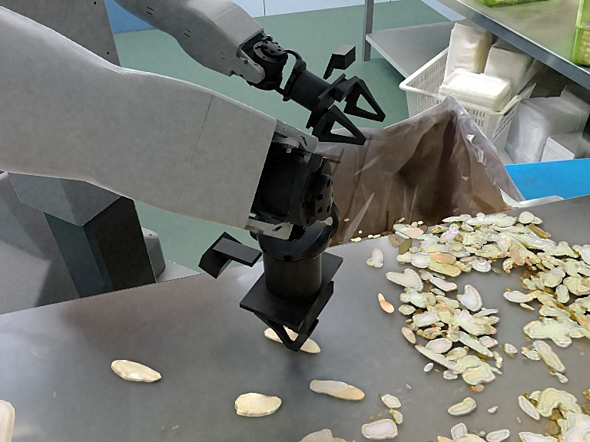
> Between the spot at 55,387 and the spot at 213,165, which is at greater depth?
The spot at 55,387
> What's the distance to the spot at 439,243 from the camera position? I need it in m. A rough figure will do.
About 0.72 m
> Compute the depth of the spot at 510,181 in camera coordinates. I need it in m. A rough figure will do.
About 1.02 m
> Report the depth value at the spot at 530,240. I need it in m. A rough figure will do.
About 0.71 m
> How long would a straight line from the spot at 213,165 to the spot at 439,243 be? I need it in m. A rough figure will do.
About 0.43 m
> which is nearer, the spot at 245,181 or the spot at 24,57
The spot at 24,57
